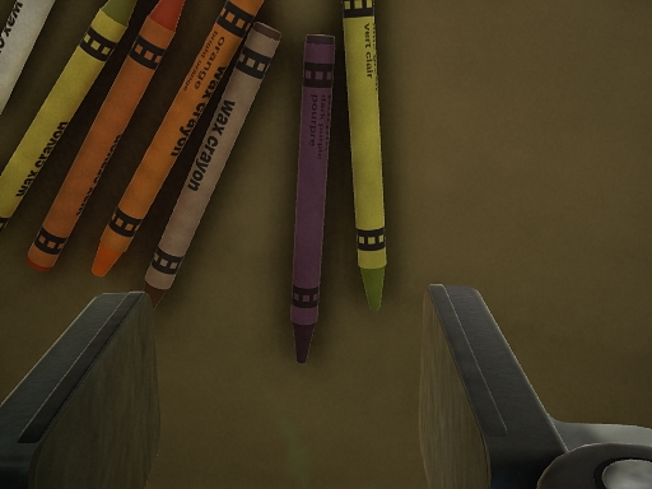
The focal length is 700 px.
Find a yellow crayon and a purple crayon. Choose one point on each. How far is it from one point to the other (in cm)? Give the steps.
Yellow crayon: at (28, 162), depth ≈ 19.0 cm
Purple crayon: at (307, 271), depth ≈ 19.5 cm
Gap in the image plane ≈ 8.1 cm
Depth gap = 19.5 - 19.0 = 0.5 cm
Total distance = √(gap in the image plane² + depth gap²) = √(8.1² + 0.5²) = 8.1 cm
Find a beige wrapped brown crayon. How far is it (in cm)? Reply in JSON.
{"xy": [195, 190], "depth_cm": 19.0}
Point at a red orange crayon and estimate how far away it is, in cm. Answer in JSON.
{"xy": [135, 74], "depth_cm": 18.1}
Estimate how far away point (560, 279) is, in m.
0.200
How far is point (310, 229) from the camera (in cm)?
19.1
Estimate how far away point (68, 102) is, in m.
0.185
